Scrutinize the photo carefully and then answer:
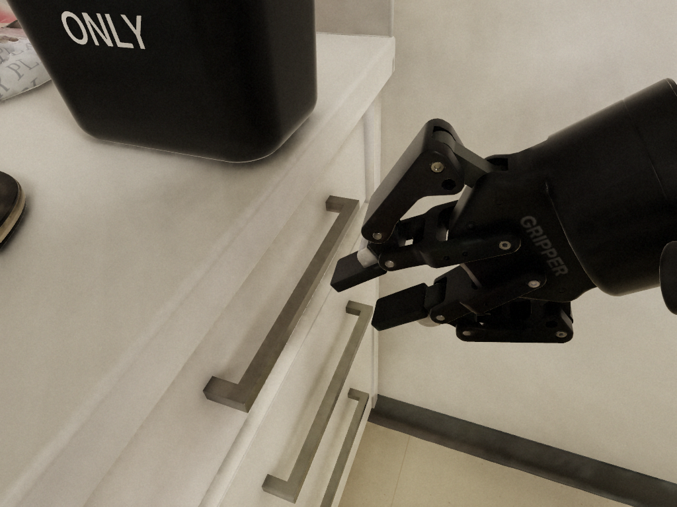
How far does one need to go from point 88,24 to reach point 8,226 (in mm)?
121

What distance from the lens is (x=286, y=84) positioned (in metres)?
0.275

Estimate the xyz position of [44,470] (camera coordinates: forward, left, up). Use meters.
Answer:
(0.155, 0.103, -0.076)

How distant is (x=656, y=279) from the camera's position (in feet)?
0.530

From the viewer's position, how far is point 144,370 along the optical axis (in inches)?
7.63

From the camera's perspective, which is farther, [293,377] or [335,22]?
[335,22]

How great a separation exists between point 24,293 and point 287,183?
0.157 metres

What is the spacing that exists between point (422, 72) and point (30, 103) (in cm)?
38.0

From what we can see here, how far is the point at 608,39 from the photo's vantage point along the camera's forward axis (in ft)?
1.317

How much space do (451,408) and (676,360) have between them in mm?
415

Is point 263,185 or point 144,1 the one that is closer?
point 144,1

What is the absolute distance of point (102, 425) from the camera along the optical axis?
0.579ft

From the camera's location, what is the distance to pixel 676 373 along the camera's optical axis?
2.081 ft

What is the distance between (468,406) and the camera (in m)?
0.881

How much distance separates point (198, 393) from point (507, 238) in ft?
0.714

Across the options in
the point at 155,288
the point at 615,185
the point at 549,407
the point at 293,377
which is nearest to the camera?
the point at 615,185

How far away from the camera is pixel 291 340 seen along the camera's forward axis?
43.1 cm

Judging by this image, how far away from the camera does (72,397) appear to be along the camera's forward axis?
170 millimetres

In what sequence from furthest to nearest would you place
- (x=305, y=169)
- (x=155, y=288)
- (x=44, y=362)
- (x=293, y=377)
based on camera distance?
1. (x=293, y=377)
2. (x=305, y=169)
3. (x=155, y=288)
4. (x=44, y=362)

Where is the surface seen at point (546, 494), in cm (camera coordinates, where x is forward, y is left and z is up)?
(91.8, -43.3, -50.4)

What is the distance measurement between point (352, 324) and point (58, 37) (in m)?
0.445

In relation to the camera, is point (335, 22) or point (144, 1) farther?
point (335, 22)

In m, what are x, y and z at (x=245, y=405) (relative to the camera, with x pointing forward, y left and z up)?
(0.287, 0.060, -0.099)
